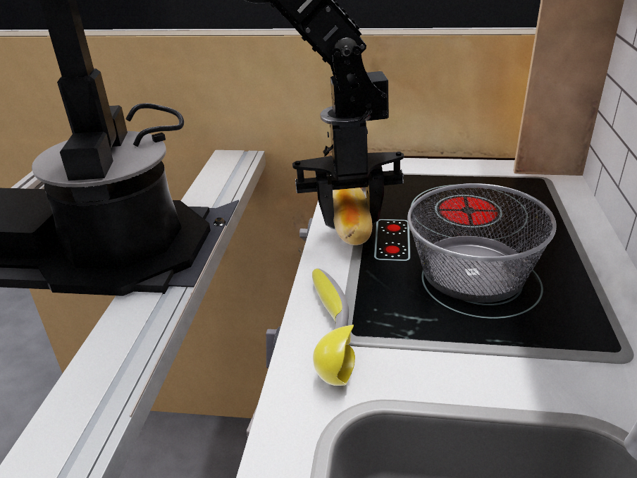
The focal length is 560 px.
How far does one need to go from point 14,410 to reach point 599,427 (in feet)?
3.451

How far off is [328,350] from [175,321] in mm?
143

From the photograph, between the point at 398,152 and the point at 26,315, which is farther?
the point at 26,315

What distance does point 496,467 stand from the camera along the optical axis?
36.9cm

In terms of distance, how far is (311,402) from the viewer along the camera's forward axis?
380 mm

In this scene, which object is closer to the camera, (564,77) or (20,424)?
(564,77)

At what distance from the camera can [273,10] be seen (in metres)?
1.008

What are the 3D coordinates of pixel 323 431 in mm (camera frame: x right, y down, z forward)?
(3, 121, 354)

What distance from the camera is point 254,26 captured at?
3.369 ft

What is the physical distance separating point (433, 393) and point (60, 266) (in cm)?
34.0

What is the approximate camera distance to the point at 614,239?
0.534m

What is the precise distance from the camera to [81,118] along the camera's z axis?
1.519 feet

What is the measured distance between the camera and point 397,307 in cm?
45.6

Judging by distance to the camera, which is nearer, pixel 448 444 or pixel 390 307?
pixel 448 444

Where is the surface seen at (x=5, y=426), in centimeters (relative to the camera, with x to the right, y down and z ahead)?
(-57.0, 34.1, 103.1)

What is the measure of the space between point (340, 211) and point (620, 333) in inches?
9.89

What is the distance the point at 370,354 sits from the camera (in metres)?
0.416

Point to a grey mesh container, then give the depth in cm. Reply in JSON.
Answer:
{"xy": [480, 259], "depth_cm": 41.3}
